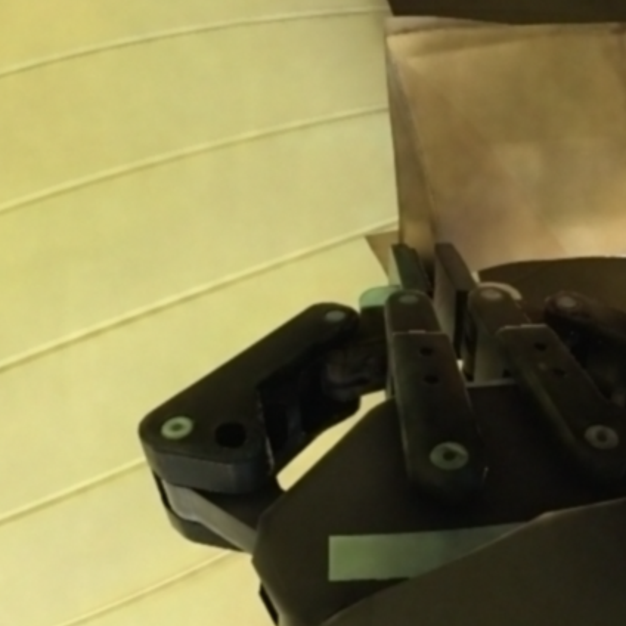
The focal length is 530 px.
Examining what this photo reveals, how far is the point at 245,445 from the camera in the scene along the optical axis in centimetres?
8.5

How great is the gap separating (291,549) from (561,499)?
0.133 ft

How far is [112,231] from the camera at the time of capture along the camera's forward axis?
0.956ft

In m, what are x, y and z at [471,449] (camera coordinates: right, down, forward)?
(0.023, 0.020, 0.074)

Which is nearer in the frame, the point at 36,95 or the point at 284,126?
the point at 36,95

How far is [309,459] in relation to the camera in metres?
0.348

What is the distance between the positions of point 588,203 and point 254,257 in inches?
8.18

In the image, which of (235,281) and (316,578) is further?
(235,281)

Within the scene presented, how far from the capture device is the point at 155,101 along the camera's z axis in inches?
11.77

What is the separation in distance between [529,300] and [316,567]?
0.315m

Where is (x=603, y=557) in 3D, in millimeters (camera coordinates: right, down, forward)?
(23, 20, 35)

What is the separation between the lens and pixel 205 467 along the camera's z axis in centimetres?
8.3

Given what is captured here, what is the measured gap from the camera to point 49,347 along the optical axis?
27.8cm

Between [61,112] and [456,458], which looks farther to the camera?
[61,112]

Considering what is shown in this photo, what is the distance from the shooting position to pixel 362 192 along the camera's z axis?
0.363 m

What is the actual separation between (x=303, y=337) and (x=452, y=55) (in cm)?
11.1

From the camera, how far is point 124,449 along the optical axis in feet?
0.971
